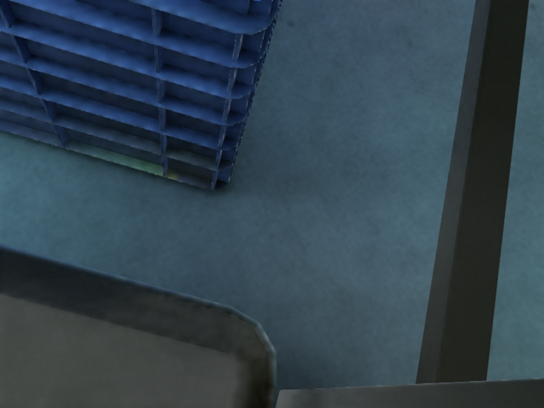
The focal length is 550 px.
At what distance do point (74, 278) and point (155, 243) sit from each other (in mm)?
219

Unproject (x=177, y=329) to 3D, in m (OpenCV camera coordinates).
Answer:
(-0.061, 0.082, 0.358)

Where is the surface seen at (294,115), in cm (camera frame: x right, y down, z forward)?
(2.7, -10.7, 66.1)

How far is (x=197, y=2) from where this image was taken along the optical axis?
334 mm

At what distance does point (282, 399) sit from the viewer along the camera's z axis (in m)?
0.525

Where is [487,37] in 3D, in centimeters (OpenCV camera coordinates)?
(20.7, -16.0, 52.8)

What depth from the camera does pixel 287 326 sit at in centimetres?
57.7

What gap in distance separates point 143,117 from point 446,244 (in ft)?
0.944

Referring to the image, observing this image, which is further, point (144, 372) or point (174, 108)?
point (174, 108)

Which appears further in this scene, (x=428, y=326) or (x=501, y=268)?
(x=501, y=268)

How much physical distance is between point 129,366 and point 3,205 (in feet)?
1.023

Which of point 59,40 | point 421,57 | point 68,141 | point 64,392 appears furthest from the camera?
point 421,57

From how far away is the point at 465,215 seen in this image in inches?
18.16

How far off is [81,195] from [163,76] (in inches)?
9.34

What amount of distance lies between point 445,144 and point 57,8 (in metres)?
0.483

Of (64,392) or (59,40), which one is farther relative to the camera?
(59,40)

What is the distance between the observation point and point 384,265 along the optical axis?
61.7 cm

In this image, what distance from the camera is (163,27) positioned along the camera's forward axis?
36.8 centimetres

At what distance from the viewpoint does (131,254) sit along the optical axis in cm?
57.6

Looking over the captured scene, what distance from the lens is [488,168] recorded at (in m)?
0.480

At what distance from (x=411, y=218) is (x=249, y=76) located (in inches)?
12.49

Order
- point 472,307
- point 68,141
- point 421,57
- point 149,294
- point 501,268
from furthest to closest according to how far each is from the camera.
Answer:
point 421,57 > point 501,268 > point 68,141 > point 472,307 > point 149,294

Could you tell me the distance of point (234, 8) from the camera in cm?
33.3
